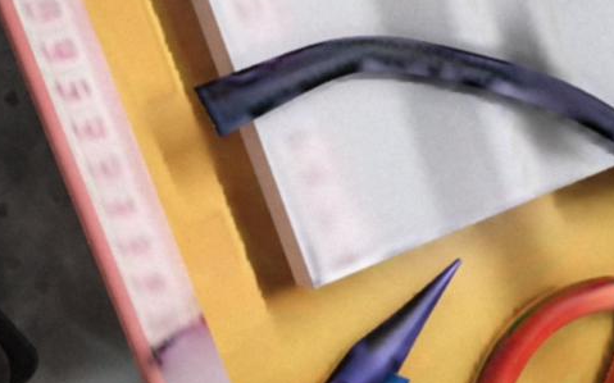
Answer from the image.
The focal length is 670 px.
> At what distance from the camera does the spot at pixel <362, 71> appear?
16.1 cm
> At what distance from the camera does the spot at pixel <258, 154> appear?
16.3 cm
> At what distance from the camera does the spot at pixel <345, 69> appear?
15.9 cm
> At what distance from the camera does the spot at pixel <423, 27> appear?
16.8 cm
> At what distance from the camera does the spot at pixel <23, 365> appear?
63.8 cm
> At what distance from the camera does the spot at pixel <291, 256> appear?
16.8 cm
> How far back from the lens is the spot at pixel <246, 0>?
15.8 cm
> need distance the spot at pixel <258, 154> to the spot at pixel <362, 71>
3.1 cm
